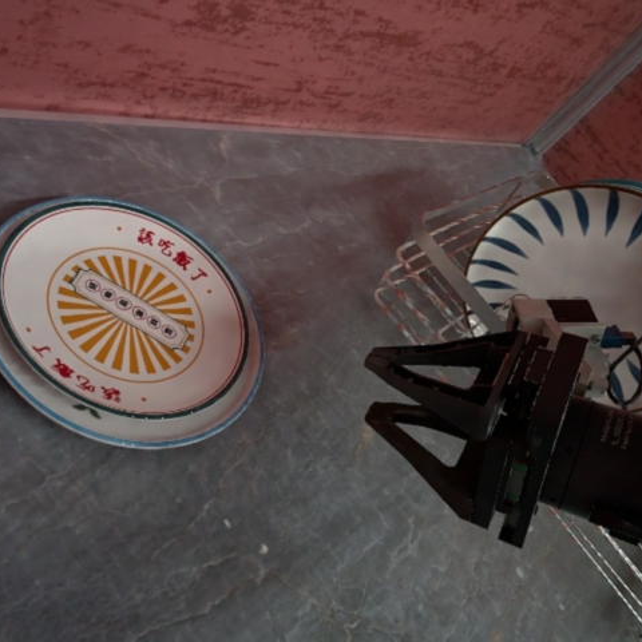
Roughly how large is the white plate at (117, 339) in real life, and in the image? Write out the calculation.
Real span ≈ 17.8 cm
Edges: (0, 250), (241, 371)
Span in pixels = sqrt((241 - 0)^2 + (371 - 250)^2) = 270 px
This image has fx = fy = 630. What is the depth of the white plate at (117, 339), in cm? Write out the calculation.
Distance = focal length * real span / span in pixels = 630 * 17.8 / 270 = 41.5 cm
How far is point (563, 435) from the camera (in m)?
0.296
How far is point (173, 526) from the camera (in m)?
0.384
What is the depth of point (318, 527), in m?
0.435
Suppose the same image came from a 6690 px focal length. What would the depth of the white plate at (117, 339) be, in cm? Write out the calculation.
Distance = focal length * real span / span in pixels = 6690 * 17.8 / 270 = 441.0 cm
